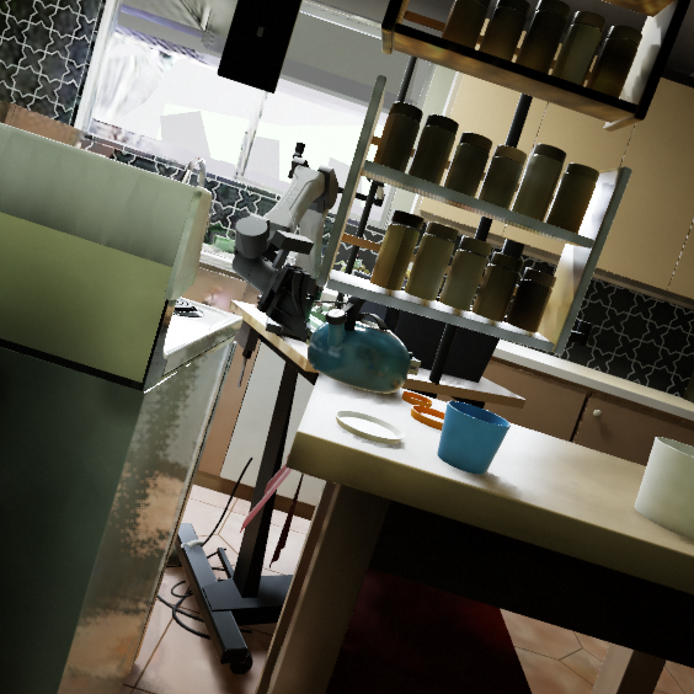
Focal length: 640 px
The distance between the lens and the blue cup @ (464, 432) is 84.3 centimetres.
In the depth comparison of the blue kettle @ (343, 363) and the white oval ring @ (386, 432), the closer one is the white oval ring.
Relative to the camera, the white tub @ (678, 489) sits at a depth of 87.8 centimetres.
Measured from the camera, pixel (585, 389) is 257.7 centimetres away.
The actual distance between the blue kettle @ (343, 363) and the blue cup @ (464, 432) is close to 34.5 centimetres.
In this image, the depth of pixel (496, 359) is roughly 257.1 centimetres.
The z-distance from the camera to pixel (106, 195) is 83.0 centimetres.
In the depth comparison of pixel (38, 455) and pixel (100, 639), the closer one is pixel (38, 455).
